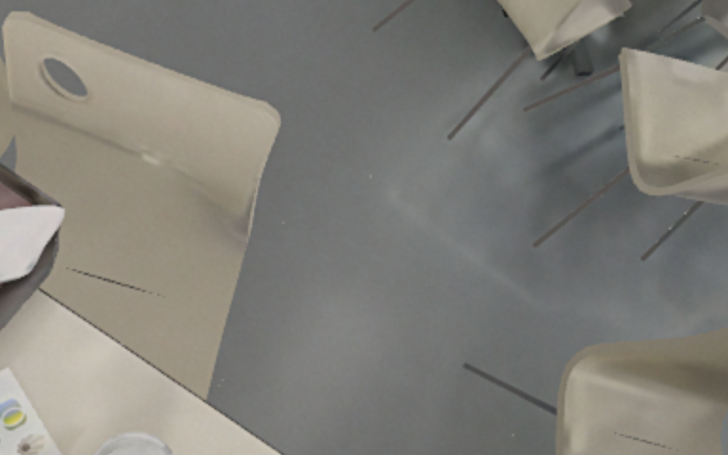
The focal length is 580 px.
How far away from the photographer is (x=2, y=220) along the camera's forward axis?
2.116ft

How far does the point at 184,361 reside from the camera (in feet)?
3.276

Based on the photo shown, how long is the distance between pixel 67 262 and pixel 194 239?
0.735ft

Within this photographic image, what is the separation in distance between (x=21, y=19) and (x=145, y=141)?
0.223m

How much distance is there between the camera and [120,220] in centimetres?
103.1

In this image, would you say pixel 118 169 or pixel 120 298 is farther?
pixel 120 298

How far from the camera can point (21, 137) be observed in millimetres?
855

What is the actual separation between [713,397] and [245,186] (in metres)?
1.191

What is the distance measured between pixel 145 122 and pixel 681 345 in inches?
39.50

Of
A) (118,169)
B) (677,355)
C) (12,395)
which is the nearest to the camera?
(12,395)

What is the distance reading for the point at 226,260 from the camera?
3.552ft

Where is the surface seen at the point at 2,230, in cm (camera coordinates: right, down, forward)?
(-41.8, 0.3, 63.9)

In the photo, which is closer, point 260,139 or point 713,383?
point 260,139

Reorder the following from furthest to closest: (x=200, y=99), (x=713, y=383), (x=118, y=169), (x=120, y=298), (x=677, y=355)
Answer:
(x=713, y=383) > (x=677, y=355) > (x=120, y=298) > (x=118, y=169) > (x=200, y=99)

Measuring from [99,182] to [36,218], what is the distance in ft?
1.100

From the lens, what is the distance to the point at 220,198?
3.051ft

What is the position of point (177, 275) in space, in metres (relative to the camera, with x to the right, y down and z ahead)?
(-0.349, 0.090, 1.052)

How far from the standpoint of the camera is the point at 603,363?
50.71 inches

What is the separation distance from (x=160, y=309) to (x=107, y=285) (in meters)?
0.103

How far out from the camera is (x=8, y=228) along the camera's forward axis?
25.24 inches

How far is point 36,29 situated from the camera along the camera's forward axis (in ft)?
2.142

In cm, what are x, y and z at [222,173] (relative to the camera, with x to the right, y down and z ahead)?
(-21.2, -8.1, 85.0)

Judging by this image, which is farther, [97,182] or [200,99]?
[97,182]
